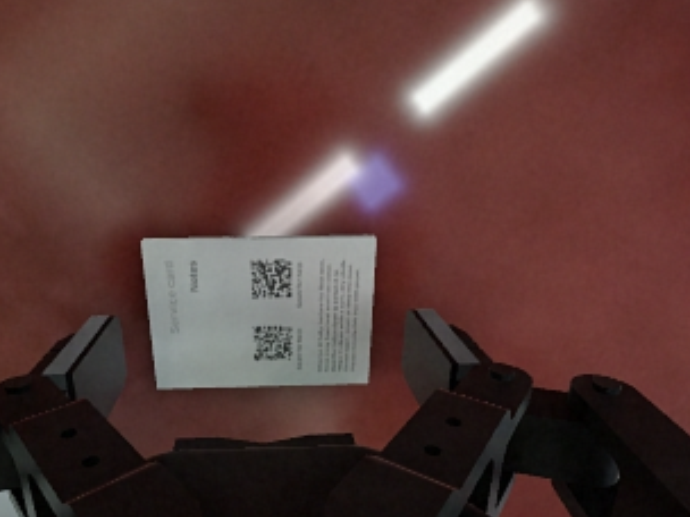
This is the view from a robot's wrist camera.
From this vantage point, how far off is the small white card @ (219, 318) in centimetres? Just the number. 15.7
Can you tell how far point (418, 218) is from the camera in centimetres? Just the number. 16.3
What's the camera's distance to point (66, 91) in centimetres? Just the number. 13.8
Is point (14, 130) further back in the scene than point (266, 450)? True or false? True.
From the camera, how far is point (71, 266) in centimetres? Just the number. 15.0
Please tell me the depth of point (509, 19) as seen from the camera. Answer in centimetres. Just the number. 15.1
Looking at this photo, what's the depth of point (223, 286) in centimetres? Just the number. 15.5
